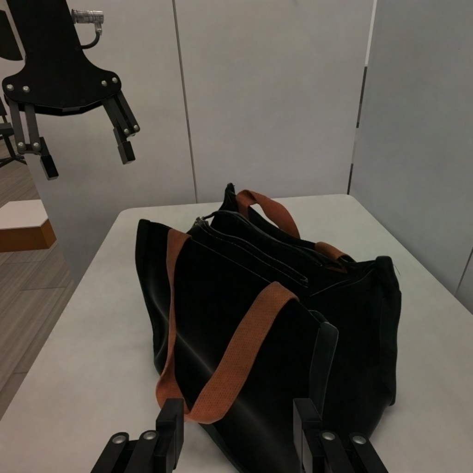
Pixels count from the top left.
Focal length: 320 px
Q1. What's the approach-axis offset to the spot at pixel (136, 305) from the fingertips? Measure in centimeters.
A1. 35.3 cm

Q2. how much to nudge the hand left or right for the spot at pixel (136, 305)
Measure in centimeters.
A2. Left by 15.5 cm

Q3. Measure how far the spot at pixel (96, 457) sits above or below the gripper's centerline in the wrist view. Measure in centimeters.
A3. Down by 12.8 cm

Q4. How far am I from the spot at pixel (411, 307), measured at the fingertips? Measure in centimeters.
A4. 41.0 cm

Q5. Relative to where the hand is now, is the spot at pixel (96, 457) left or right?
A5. Left

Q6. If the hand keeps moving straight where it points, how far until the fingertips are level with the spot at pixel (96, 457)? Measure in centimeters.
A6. 17.2 cm

